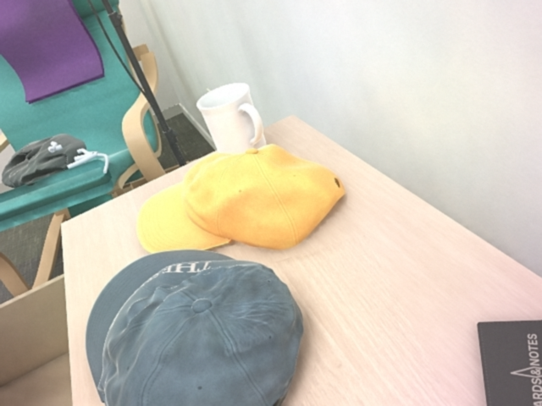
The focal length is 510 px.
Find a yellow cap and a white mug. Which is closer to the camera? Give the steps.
Yellow cap: at (274, 217), depth ≈ 53.7 cm
White mug: at (237, 106), depth ≈ 69.5 cm
Comparison: 53.7 < 69.5
Answer: yellow cap
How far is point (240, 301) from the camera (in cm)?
39.3
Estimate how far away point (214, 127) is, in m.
0.713
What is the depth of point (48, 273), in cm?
197.0
